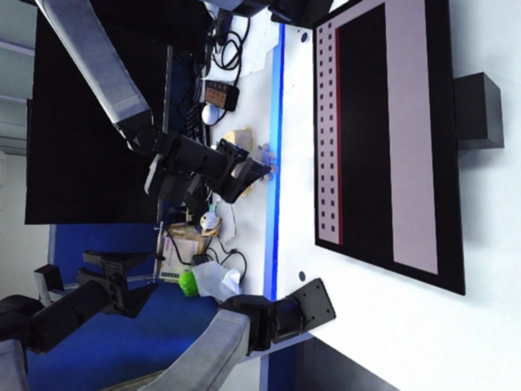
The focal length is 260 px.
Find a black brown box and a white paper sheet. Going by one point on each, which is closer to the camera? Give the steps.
Black brown box: pixel (216, 96), depth ≈ 79.5 cm
White paper sheet: pixel (269, 38), depth ≈ 63.0 cm
Compare the depths: 63.0 < 79.5
Answer: white paper sheet
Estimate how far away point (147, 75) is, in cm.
85.7
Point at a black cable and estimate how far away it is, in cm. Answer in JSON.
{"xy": [240, 60], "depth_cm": 73.0}
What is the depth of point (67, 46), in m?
0.347
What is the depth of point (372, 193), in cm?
30.2
